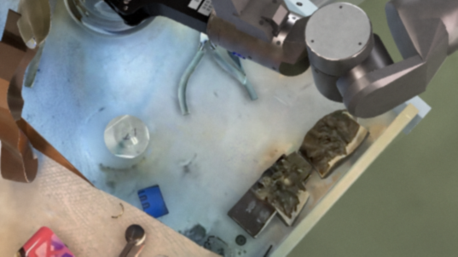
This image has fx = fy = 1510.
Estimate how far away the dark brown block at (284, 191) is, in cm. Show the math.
Physical size ~ 10.1 cm
Opposite edges: (247, 233), (309, 164)
Apparent size = sqrt((309 - 247)**2 + (233 - 164)**2) = 93 px
Distance = focal length * physical size / apparent size = 1510 * 10.1 / 93 = 164.0 cm
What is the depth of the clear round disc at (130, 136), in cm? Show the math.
Physical size ~ 5.0 cm
Opposite edges: (104, 136), (149, 136)
Apparent size = 149 - 104 = 45 px
Distance = focal length * physical size / apparent size = 1510 * 5.0 / 45 = 167.8 cm
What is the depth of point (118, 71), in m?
1.69
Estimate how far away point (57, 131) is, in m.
1.66
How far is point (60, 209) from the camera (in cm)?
134.9
